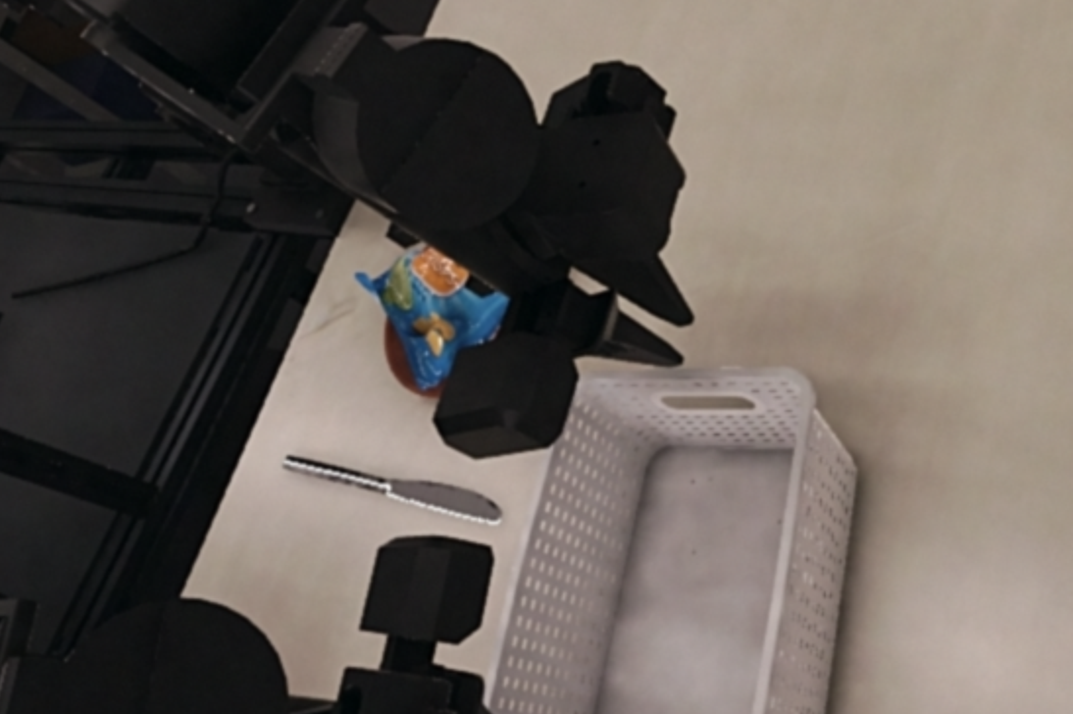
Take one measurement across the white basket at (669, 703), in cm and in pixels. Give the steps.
Physical size ~ 16.8 cm
Edges: (510, 578), (837, 622)
Apparent size = sqrt((837 - 510)**2 + (622 - 578)**2) = 330 px
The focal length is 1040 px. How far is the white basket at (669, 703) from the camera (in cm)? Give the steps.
Distance = focal length * physical size / apparent size = 1040 * 16.8 / 330 = 52.9 cm
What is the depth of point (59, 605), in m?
0.869
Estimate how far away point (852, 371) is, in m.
0.584
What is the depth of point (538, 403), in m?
0.398
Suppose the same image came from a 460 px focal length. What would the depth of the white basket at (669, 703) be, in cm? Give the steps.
Distance = focal length * physical size / apparent size = 460 * 16.8 / 330 = 23.4 cm
